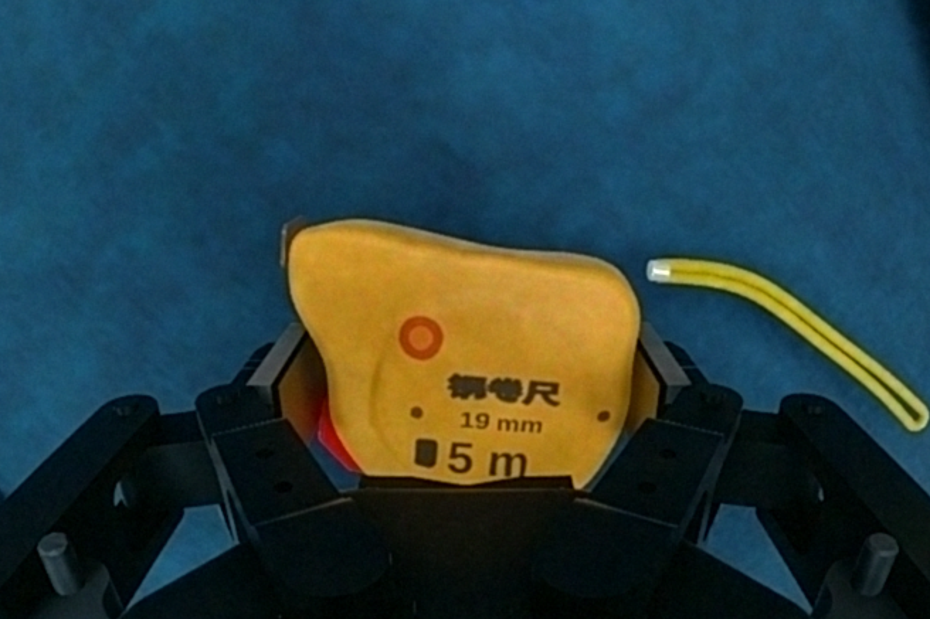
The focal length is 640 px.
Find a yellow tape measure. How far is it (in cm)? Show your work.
Location: (513, 373)
Endpoints: (314, 341), (630, 376)
Apparent span = sqrt((630 - 314)**2 + (376 - 341)**2) = 318 px
Physical span ~ 6.8 cm
Depth = focal length * physical span / apparent span = 640 * 6.8 / 318 = 13.7 cm
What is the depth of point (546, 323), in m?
0.129
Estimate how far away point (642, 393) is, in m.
0.129
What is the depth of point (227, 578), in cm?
6.7
